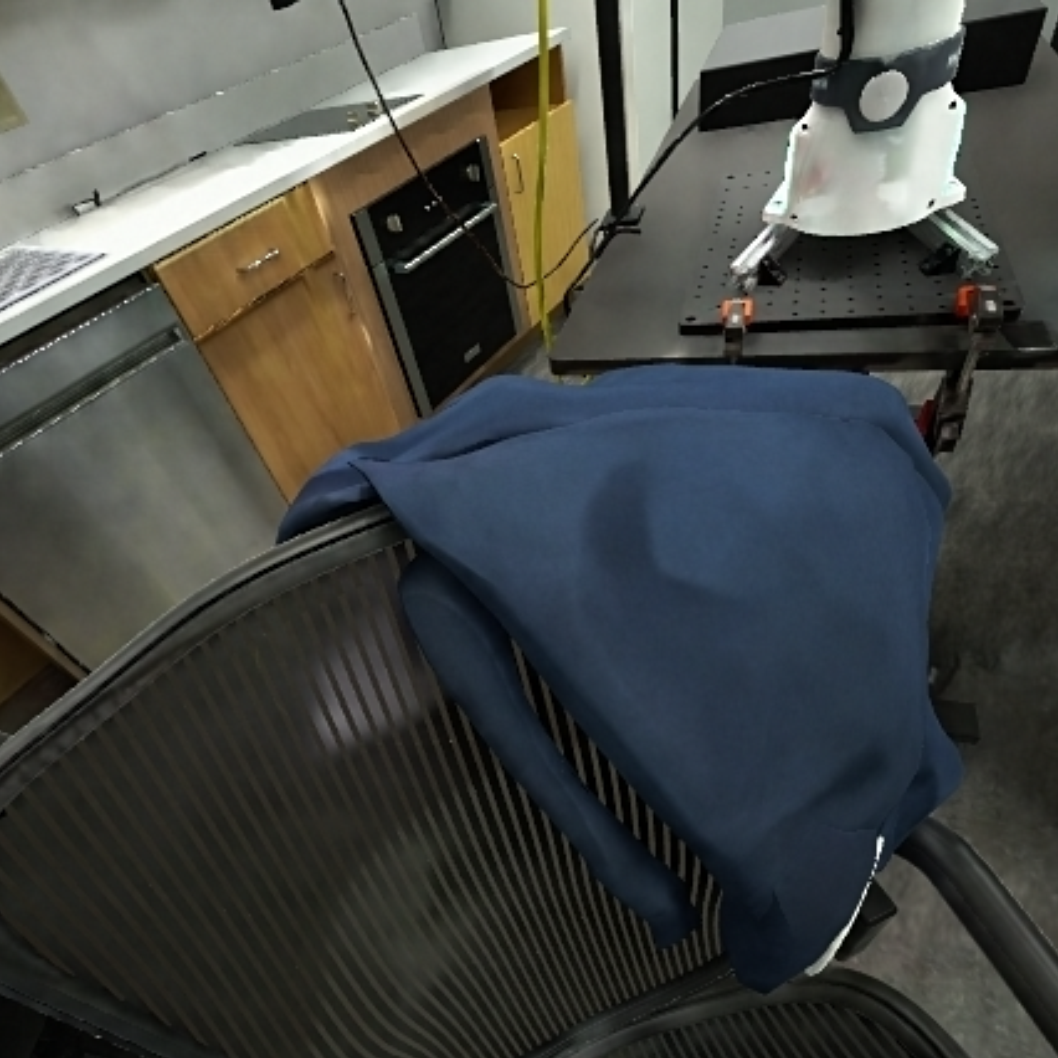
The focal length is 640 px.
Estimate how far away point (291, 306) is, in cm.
154.6
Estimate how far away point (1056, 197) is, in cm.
72.3
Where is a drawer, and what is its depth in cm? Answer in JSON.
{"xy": [194, 276], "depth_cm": 134.3}
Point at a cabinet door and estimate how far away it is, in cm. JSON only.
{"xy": [329, 383], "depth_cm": 169.9}
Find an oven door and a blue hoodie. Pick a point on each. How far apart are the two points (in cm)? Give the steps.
Oven door: pixel (440, 279), depth ≈ 189.0 cm
Blue hoodie: pixel (756, 731), depth ≈ 29.4 cm
Offset across the image ≈ 103.6 cm
Depth offset = 189.0 − 29.4 = 159.6 cm
Straight-line distance = √(offset across the image² + depth offset²) = √(103.6² + 159.6²) = 190.3 cm
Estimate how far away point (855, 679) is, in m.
0.29
